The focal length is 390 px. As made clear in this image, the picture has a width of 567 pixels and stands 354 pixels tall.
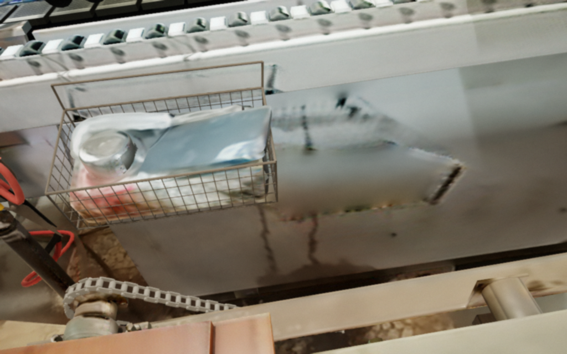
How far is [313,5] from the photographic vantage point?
46.6cm

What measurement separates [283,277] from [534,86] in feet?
2.334

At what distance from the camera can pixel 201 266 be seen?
3.142 ft

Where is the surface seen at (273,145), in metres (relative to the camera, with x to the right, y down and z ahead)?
(-0.012, -0.036, 0.433)

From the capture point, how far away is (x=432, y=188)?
0.846 meters

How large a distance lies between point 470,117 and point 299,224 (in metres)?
0.414

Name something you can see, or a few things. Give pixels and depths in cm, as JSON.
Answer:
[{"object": "red hose", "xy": [58, 250], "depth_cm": 81.2}, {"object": "wire basket", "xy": [271, 161], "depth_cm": 41.9}, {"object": "small jar", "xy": [99, 162], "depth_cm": 43.9}]

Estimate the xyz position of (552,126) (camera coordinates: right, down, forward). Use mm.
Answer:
(525, -99, 754)

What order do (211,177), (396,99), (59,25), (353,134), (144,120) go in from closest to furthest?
(211,177)
(144,120)
(59,25)
(396,99)
(353,134)

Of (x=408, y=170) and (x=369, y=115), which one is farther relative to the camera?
(x=408, y=170)

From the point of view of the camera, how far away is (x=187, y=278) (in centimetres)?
98.7

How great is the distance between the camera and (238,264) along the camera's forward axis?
96.6 centimetres

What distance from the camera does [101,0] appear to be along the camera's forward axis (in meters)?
0.520

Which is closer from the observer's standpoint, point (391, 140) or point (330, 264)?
point (391, 140)

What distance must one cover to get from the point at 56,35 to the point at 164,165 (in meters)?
0.268

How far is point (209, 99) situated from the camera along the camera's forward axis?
0.503 m

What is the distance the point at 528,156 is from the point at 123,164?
30.84 inches

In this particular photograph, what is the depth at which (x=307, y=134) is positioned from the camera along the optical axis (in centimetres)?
70.3
